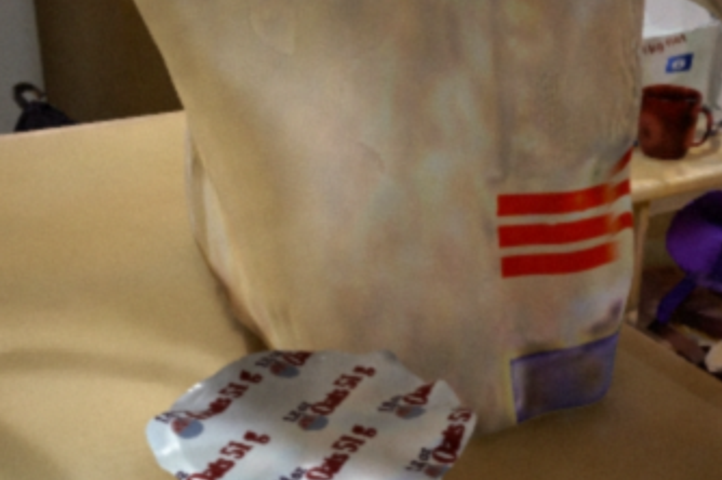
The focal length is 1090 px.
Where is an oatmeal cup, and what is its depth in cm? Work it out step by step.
Pixel: (342, 478)
Edge pixels: (156, 456), (459, 456)
Span in the image = 459 - 156 = 303 px
Real span ≈ 9.2 cm
Depth = focal length * real span / span in the image = 1090 * 9.2 / 303 = 33.1 cm
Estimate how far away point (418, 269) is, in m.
0.46
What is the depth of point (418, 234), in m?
0.46
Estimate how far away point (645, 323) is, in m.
2.02
